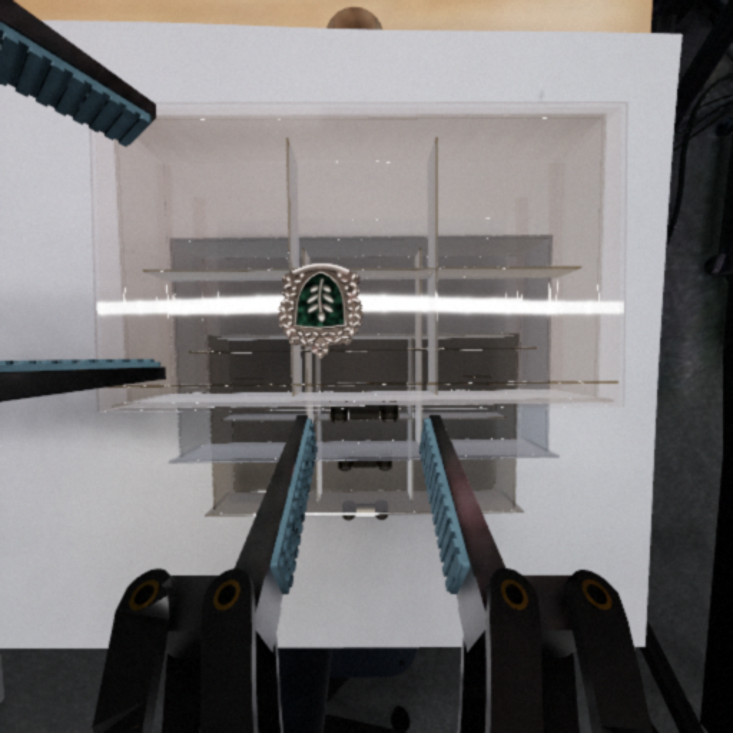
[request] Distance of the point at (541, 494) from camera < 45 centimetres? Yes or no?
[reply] yes
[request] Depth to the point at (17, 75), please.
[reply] 8 centimetres
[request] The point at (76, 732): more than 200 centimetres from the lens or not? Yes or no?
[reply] no
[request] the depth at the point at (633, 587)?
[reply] 23 centimetres
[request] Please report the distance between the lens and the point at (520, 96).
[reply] 21 centimetres
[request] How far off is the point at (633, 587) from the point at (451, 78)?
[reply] 44 centimetres
